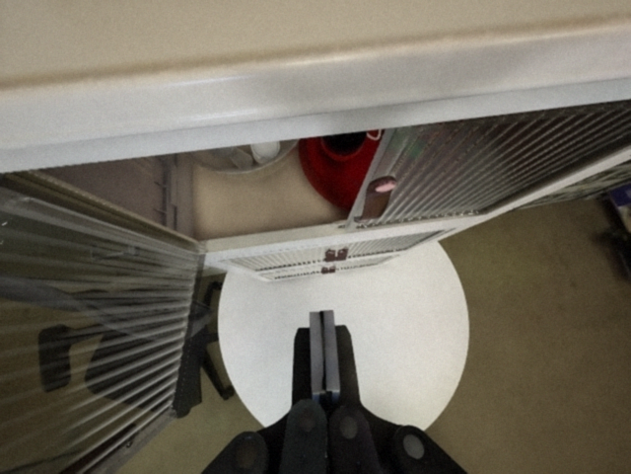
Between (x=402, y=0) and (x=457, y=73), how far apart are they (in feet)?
0.10

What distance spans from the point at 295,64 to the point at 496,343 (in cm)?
198.0

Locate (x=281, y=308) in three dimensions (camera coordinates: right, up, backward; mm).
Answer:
(-125, -262, -837)

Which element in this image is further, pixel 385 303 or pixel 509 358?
pixel 509 358

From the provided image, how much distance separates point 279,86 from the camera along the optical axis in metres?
0.08

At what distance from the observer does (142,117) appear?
0.08m

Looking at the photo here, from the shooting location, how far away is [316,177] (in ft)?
1.16

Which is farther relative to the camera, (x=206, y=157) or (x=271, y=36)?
(x=206, y=157)

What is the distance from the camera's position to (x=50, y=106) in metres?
0.07

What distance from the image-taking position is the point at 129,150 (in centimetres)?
9.9

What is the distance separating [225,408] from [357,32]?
1797 millimetres

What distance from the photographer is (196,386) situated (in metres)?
1.02

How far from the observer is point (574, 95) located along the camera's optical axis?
0.10 metres

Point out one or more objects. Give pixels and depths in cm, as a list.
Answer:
- red plate [303,144]: 36.6 cm

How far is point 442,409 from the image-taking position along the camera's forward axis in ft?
2.48

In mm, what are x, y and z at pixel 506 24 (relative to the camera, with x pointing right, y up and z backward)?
(62, 69, -74)

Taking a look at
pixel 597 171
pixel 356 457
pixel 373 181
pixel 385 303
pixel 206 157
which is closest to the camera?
pixel 356 457

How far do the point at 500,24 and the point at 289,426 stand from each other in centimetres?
14.3
